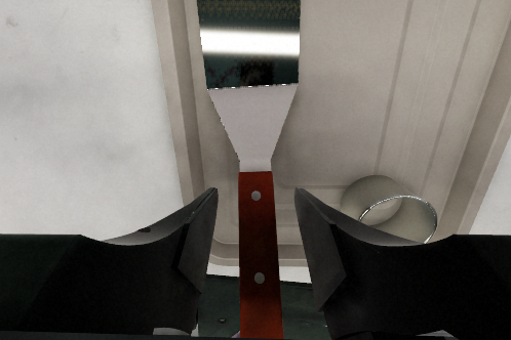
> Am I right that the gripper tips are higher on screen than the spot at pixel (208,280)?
Yes.
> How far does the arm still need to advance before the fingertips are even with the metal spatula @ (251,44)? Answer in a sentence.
Ignoring sideways offset, the metal spatula @ (251,44) is ahead of the fingertips along the approach axis by 2.9 in.
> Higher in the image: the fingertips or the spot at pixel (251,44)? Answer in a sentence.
The spot at pixel (251,44) is higher in the image.
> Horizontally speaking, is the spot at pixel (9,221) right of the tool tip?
No.
